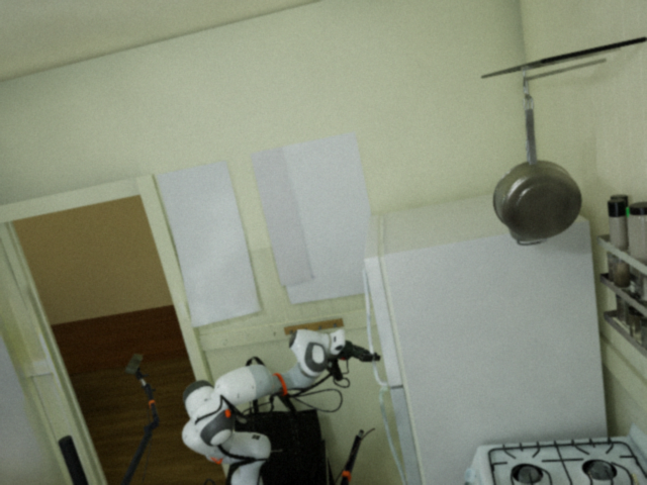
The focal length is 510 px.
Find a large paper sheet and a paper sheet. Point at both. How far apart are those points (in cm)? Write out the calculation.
Large paper sheet: pixel (214, 253), depth ~ 267.5 cm
Paper sheet: pixel (326, 226), depth ~ 259.4 cm
Offset across the image ~ 59.8 cm
Depth offset = 267.5 - 259.4 = 8.1 cm
Distance = sqrt(offset across the image**2 + depth offset**2) = sqrt(59.8**2 + 8.1**2) = 60.3 cm
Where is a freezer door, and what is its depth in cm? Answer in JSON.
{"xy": [390, 355], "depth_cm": 191.4}
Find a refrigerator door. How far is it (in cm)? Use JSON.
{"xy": [408, 459], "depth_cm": 202.0}
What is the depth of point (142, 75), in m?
2.496
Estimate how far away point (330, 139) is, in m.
2.482
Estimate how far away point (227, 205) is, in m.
2.617
